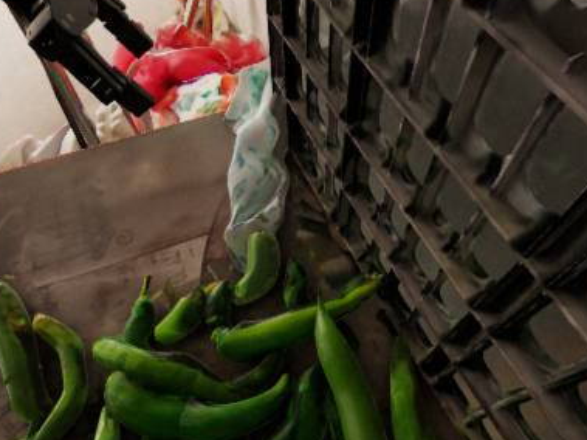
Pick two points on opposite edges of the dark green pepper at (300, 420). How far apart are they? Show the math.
Actual size ≈ 2.7 cm
Endpoints: (287, 413), (325, 433)
Apparent size = √((325 - 287)² + (433 - 413)²) = 43 px
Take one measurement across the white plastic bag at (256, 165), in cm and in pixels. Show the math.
Actual size ≈ 5.3 cm
Endpoints: (229, 166), (284, 165)
Apparent size = √((284 - 229)² + (166 - 165)²) = 55 px
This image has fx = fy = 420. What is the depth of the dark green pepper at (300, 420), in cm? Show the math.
Depth = focal length × actual size / apparent size = 420 × 2.7 / 43 = 26.4 cm
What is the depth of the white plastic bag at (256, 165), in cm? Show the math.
Depth = focal length × actual size / apparent size = 420 × 5.3 / 55 = 40.5 cm
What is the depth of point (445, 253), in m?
0.21
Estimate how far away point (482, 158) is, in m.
0.16
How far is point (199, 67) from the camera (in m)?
1.42
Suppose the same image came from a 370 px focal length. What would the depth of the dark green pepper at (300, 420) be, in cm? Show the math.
Depth = focal length × actual size / apparent size = 370 × 2.7 / 43 = 23.2 cm
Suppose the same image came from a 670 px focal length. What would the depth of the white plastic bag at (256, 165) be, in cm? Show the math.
Depth = focal length × actual size / apparent size = 670 × 5.3 / 55 = 64.6 cm
